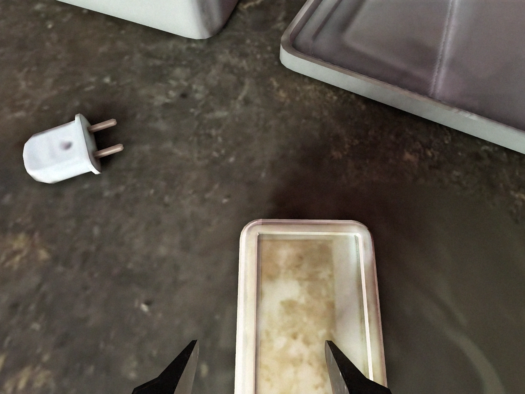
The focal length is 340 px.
> tool tip to point (472, 28), in tool frame
Right: 0.144 m, then up: 0.151 m, then forward: 0.129 m
> tool tip to point (199, 21), in tool frame
Left: 0.039 m, then up: 0.149 m, then forward: 0.108 m
> tool tip to the white plug, in tool frame
Left: 0.105 m, then up: 0.074 m, then forward: 0.069 m
> tool tip to point (431, 0), in tool frame
Right: 0.120 m, then up: 0.172 m, then forward: 0.141 m
